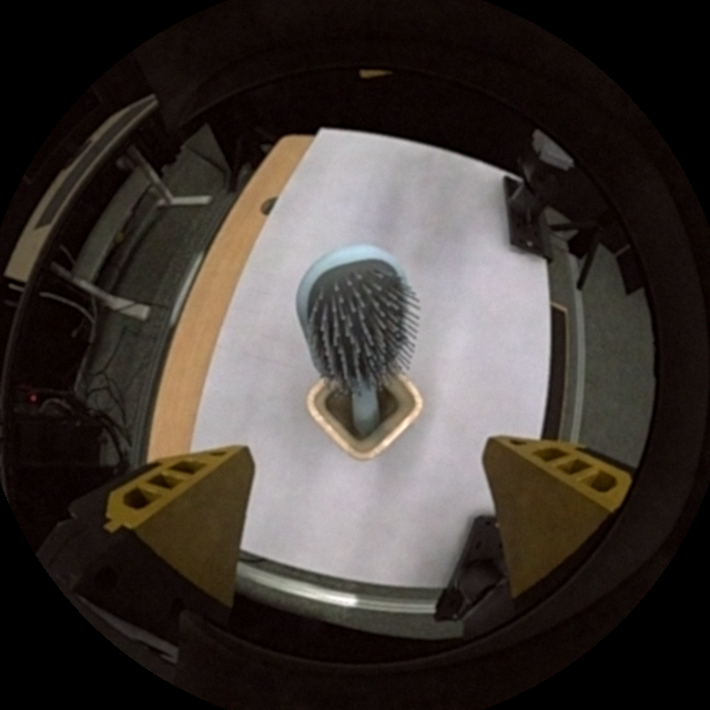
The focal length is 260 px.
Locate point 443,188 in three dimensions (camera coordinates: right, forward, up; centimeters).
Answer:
(16.3, 39.2, 30.8)

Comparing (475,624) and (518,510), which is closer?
(518,510)

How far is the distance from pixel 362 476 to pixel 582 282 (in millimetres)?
1577

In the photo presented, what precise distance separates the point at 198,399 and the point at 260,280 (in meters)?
0.200

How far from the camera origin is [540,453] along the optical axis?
0.068m

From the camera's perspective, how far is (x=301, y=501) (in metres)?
0.292

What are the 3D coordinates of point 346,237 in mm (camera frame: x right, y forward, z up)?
(-13, 365, 176)

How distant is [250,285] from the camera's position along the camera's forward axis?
0.347 m

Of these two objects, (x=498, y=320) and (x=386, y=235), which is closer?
(x=498, y=320)

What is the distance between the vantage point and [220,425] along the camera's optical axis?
30.8 centimetres

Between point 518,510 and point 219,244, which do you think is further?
point 219,244

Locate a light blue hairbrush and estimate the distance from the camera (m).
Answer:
(358, 325), 0.156 m

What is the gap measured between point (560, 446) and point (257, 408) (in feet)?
1.046

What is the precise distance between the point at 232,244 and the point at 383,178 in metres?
0.293

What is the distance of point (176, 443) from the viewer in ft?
1.046

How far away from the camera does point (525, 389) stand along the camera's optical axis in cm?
32.1

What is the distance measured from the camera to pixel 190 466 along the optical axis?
0.071m

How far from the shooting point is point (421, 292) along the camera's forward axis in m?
0.348
